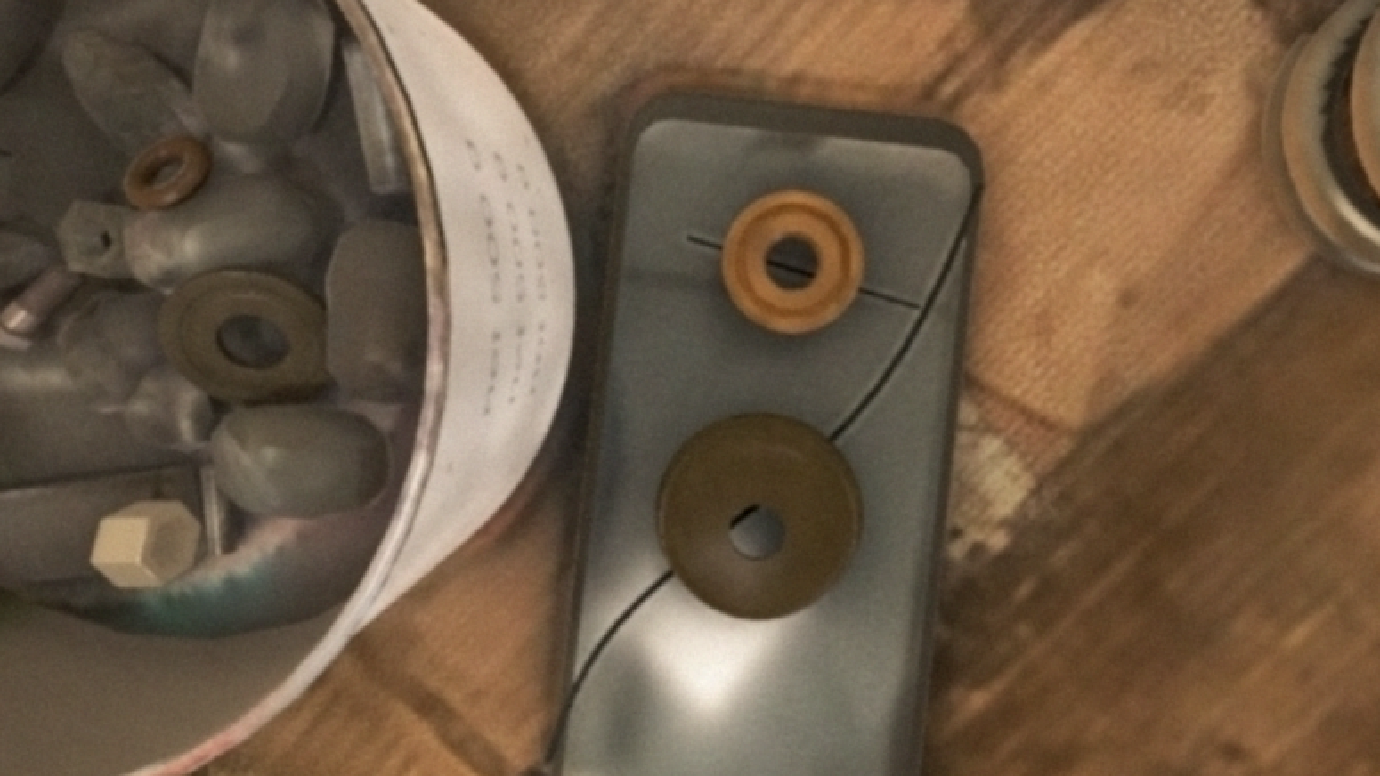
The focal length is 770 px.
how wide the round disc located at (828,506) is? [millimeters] About 42 millimeters, judging by the image.
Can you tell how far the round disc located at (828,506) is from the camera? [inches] Maybe 5.9 inches.
